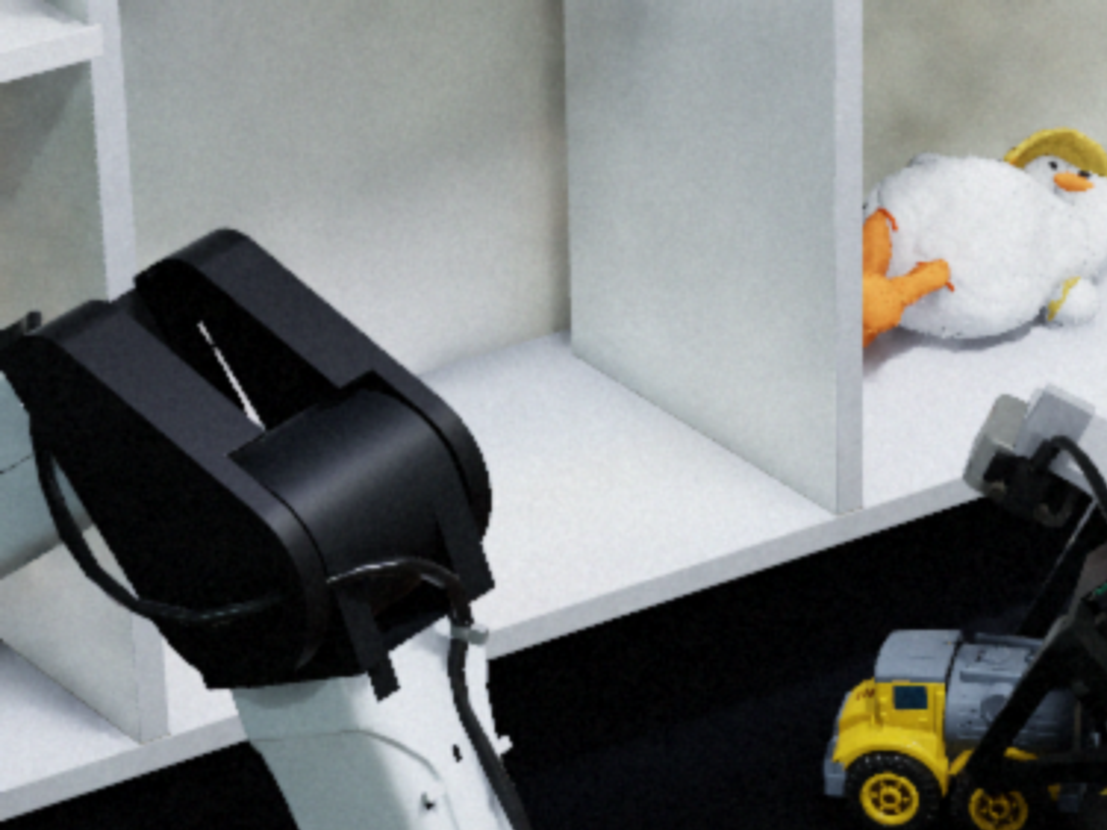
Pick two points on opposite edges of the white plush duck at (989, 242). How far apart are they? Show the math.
Physical size ≈ 6.9 cm
Endpoints: (980, 159), (999, 332)
Size in the image = √((999 - 980)² + (332 - 159)²) = 174 px
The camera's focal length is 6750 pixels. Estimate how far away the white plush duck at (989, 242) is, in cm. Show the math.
Depth = focal length · physical size / size in the image = 6750 · 6.9 / 174 = 267.7 cm
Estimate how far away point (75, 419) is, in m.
1.95
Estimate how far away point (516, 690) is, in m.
2.64
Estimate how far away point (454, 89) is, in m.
2.65
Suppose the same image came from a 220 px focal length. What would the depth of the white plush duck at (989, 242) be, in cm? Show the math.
Depth = focal length · physical size / size in the image = 220 · 6.9 / 174 = 8.7 cm
